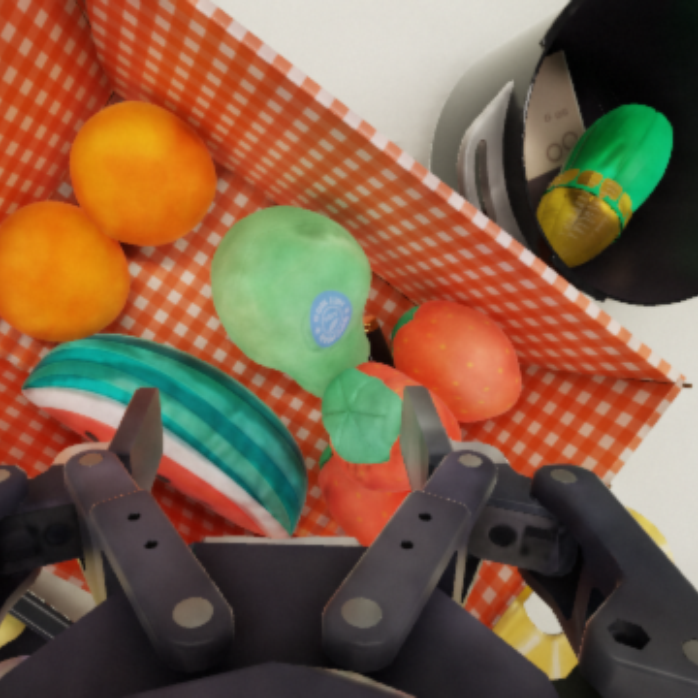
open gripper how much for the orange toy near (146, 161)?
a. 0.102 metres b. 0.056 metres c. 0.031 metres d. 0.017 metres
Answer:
b. 0.056 metres
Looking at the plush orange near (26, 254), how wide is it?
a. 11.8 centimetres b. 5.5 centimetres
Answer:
b. 5.5 centimetres
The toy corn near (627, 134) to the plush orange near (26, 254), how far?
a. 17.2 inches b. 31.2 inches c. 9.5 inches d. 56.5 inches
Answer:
c. 9.5 inches
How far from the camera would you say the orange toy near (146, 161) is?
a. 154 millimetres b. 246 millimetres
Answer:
b. 246 millimetres
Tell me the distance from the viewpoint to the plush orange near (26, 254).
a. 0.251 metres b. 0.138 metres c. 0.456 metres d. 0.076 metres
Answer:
a. 0.251 metres
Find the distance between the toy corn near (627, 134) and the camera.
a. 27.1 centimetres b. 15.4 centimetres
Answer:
a. 27.1 centimetres
